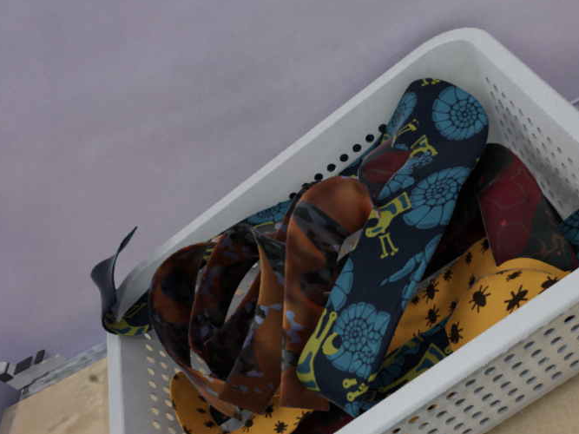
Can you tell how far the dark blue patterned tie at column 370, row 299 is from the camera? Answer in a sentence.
In camera coordinates, the dark blue patterned tie at column 370, row 299 has a depth of 429 mm.
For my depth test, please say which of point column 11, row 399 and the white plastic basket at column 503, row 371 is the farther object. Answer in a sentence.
Between point column 11, row 399 and the white plastic basket at column 503, row 371, the one lying at greater depth is point column 11, row 399.
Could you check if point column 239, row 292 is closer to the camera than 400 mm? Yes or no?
no
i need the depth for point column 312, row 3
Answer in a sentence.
Relative to the camera, point column 312, row 3 sits at a depth of 557 mm.
